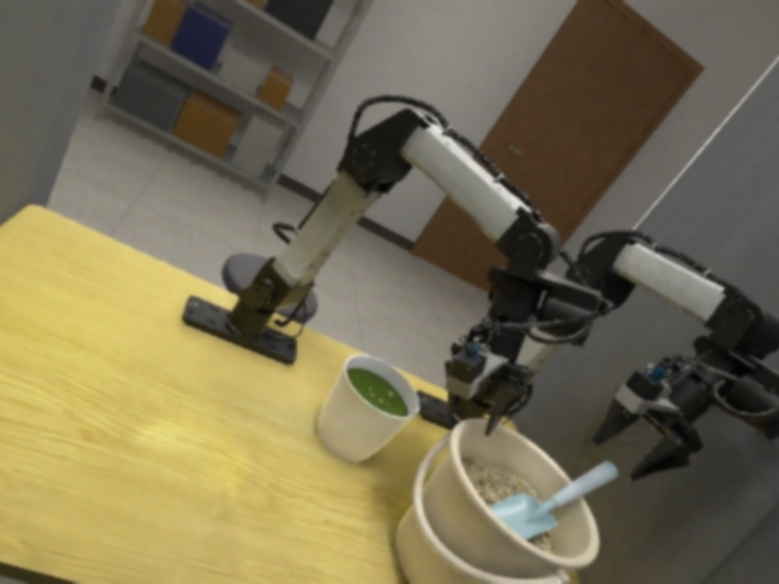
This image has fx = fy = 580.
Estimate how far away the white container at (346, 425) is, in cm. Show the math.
Physical size ≈ 16.1 cm
Edge pixels: (324, 444), (397, 371)
Size in the image = √((397 − 324)² + (444 − 371)²) = 103 px
Distance = focal length × physical size ÷ size in the image = 580 × 16.1 ÷ 103 = 90.7 cm
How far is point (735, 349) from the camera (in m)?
0.727
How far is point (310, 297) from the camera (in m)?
1.854
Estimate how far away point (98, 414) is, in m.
0.692
